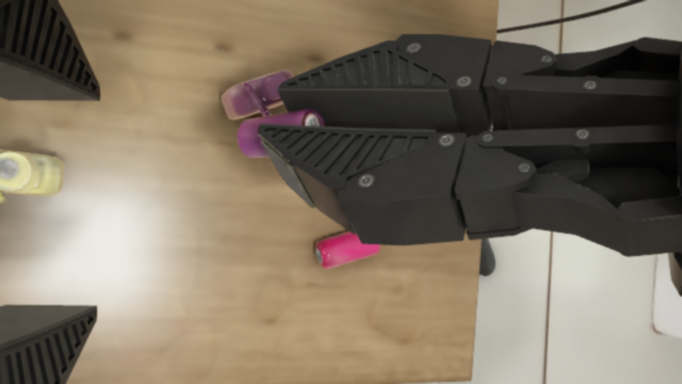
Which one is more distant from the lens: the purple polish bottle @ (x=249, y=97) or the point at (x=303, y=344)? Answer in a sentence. The point at (x=303, y=344) is further away.
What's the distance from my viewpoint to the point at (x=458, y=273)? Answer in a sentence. I'd say 0.440 m.
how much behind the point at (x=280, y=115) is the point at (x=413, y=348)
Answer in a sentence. Depth difference is 0.183 m.
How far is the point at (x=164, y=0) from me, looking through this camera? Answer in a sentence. The camera is 0.368 m from the point at (x=164, y=0).
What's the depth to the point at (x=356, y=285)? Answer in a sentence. That's 0.413 m.
